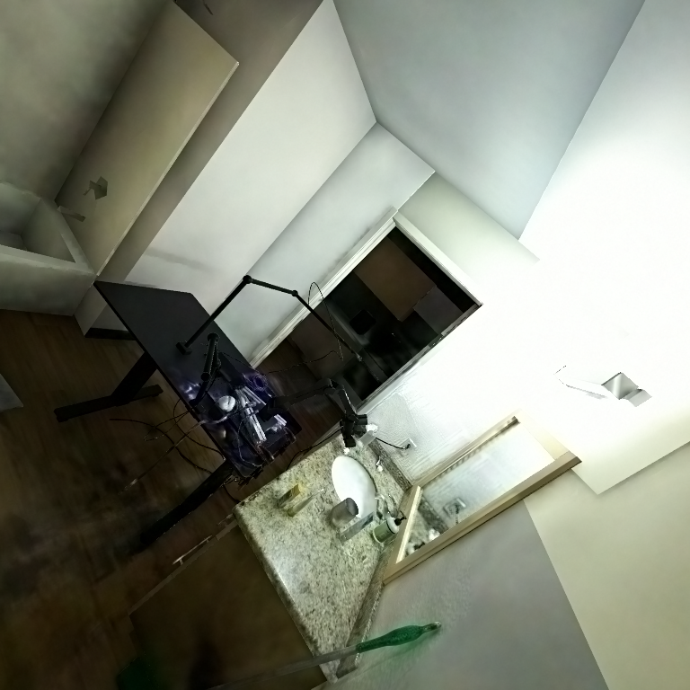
**Question:** Of the spot at column 506, row 580 and the grey metal cup at column 350, row 508, which lies nearer to the camera?
[a] the spot at column 506, row 580
[b] the grey metal cup at column 350, row 508
**Answer:** a

**Question:** Which has the larger depth value, the spot at column 493, row 582 or the spot at column 497, row 386?
[a] the spot at column 497, row 386
[b] the spot at column 493, row 582
**Answer:** a

**Question:** Can you estimate how far the grey metal cup at column 350, row 508 is from the spot at column 142, row 513?
[a] 246 centimetres
[b] 112 centimetres
[c] 51 centimetres
[d] 537 centimetres
**Answer:** b

**Question:** Tell me the distance from the viewpoint to the spot at column 335, row 256.
[a] 384 centimetres
[b] 218 centimetres
**Answer:** b

**Question:** How far is the spot at column 493, row 582 to the spot at column 335, row 256?
[a] 109 centimetres
[b] 60 centimetres
[c] 359 centimetres
[d] 198 centimetres
**Answer:** d

